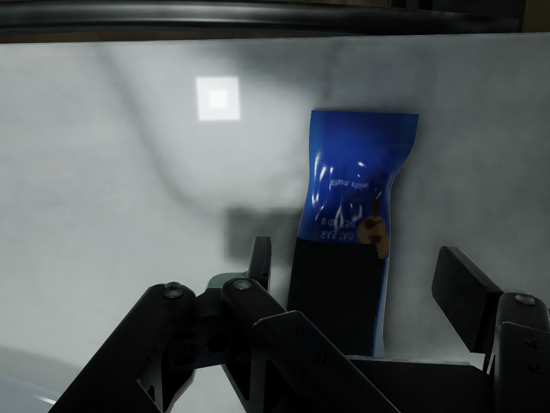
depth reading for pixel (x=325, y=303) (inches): 7
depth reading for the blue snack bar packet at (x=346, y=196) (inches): 7
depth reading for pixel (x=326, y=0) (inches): 39
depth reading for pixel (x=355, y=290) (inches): 7
